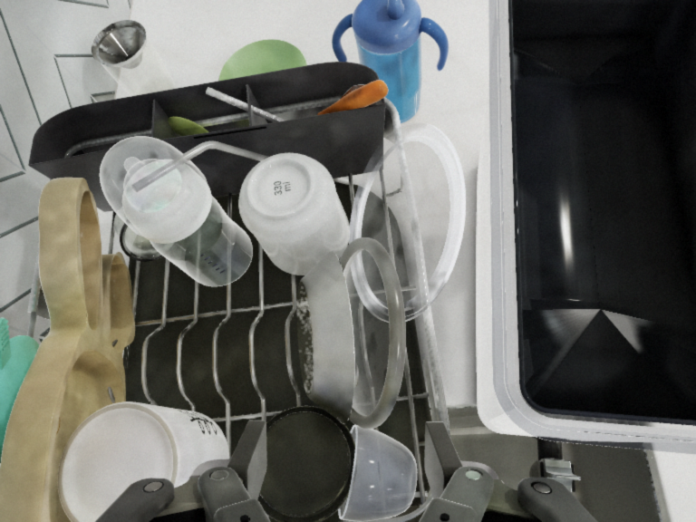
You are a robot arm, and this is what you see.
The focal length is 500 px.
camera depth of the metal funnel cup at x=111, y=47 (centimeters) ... 58.8
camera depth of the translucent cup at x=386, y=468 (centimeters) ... 33.6
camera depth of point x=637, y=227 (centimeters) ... 30.5
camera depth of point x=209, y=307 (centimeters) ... 51.2
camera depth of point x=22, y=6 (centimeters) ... 50.5
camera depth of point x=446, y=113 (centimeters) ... 56.8
